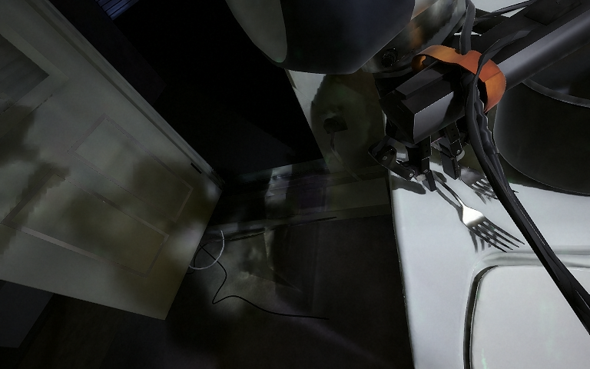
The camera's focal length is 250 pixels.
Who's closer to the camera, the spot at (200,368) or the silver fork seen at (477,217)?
silver fork seen at (477,217)
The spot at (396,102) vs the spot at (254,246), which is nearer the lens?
spot at (396,102)
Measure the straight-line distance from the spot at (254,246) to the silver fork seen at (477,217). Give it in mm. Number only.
1368
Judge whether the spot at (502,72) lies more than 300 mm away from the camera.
nope
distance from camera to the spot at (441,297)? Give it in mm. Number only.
290
